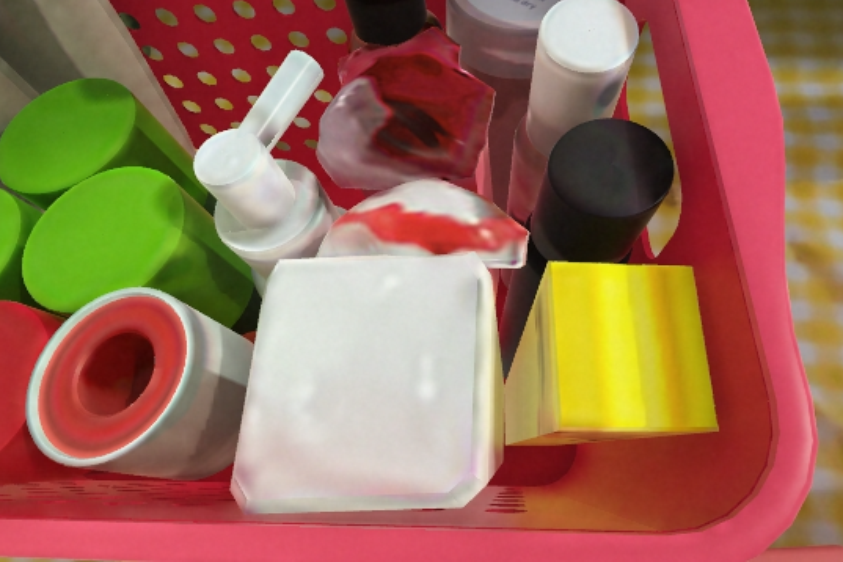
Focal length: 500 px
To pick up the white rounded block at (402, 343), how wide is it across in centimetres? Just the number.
5.3
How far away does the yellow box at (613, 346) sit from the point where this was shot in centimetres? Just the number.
9.2
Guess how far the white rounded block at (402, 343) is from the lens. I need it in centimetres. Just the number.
8.7
